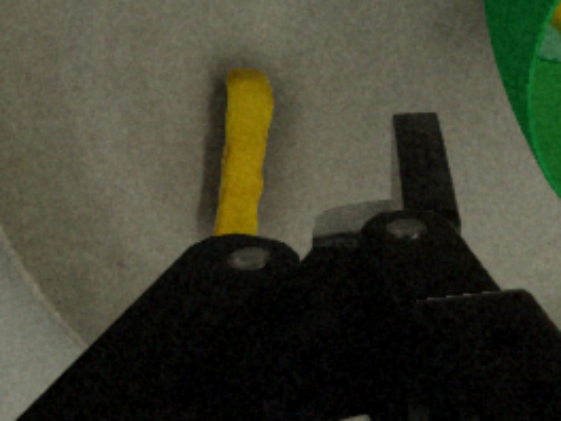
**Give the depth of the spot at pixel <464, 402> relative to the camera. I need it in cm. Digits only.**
9

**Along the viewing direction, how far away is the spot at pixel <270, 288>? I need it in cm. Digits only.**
12

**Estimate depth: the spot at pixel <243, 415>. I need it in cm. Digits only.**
11

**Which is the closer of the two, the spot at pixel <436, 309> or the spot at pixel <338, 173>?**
spot at pixel <436, 309>

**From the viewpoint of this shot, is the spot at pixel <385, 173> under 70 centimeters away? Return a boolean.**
true

